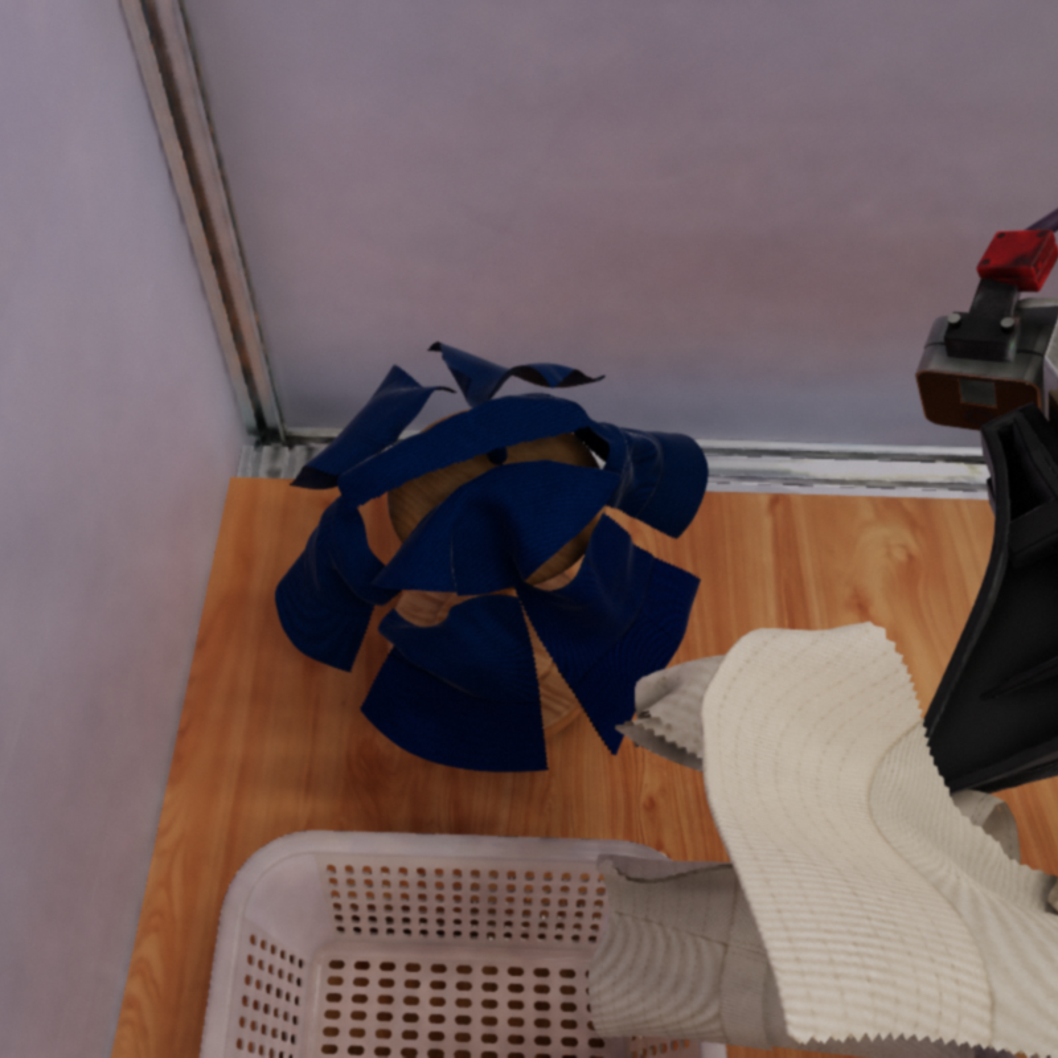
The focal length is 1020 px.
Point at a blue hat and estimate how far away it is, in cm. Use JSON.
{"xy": [472, 545], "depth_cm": 54.0}
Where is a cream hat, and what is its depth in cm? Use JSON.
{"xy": [831, 865], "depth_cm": 19.8}
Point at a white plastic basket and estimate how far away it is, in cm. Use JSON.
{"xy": [266, 909], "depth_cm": 58.5}
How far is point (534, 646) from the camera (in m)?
0.733
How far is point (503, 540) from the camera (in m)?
0.538
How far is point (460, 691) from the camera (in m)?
0.594
